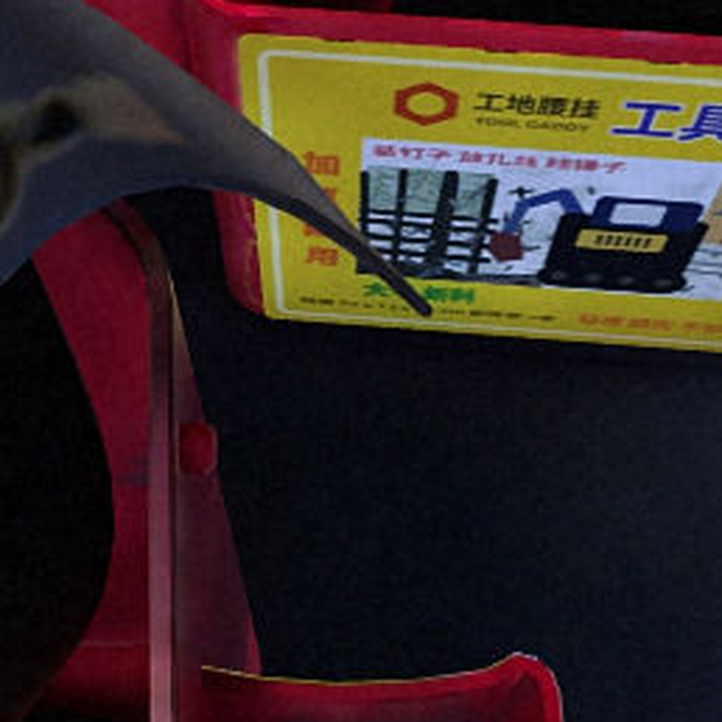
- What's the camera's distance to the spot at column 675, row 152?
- around 226 mm
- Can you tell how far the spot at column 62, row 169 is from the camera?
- around 73 mm
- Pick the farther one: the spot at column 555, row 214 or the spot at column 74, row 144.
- the spot at column 555, row 214
